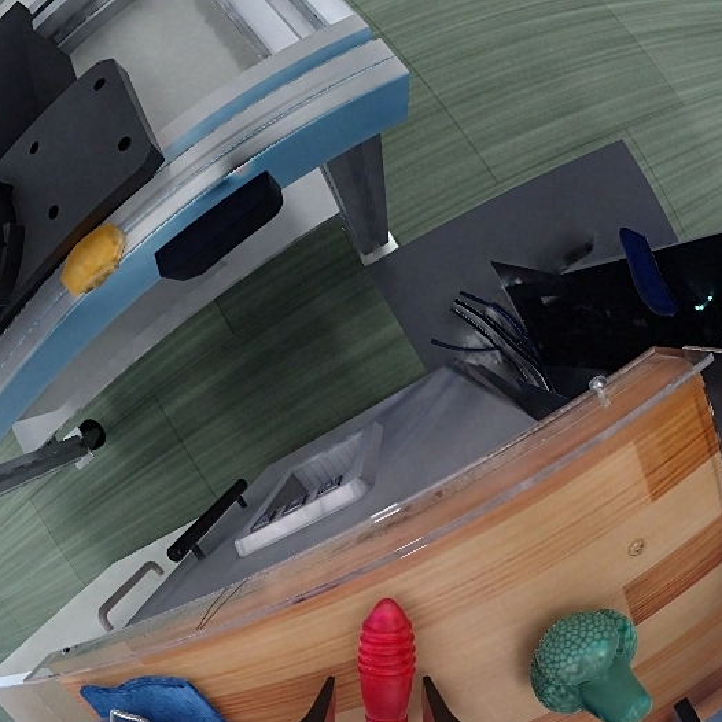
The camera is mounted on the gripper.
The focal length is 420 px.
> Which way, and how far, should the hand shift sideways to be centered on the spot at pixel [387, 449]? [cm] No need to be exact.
right: 1 cm
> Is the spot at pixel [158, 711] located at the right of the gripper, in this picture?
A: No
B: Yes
A
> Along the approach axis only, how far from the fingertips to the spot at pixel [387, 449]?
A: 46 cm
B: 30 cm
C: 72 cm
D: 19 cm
D
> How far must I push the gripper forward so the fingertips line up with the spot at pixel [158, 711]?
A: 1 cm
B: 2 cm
B
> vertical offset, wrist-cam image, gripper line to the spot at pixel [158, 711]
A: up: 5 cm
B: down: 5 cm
B
